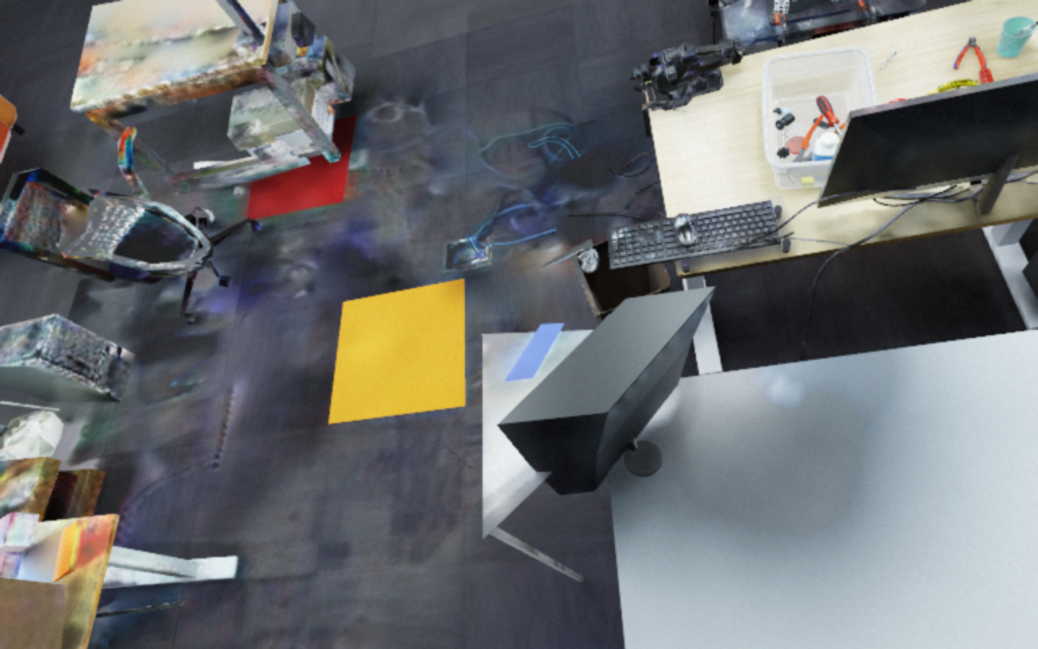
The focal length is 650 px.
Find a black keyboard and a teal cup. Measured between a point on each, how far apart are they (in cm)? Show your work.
Black keyboard: pixel (641, 244), depth ≈ 179.2 cm
Teal cup: pixel (1007, 47), depth ≈ 176.8 cm
Offset across the image ≈ 111.9 cm
Depth offset = 179.2 − 176.8 = 2.4 cm
Total distance = √(offset across the image² + depth offset²) = √(111.9² + 2.4²) = 111.9 cm
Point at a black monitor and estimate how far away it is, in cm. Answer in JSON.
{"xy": [879, 156], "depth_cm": 139.1}
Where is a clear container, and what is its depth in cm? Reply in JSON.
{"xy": [784, 75], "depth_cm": 188.0}
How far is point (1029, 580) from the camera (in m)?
1.278
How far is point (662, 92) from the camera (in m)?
2.039
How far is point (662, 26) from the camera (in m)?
3.327
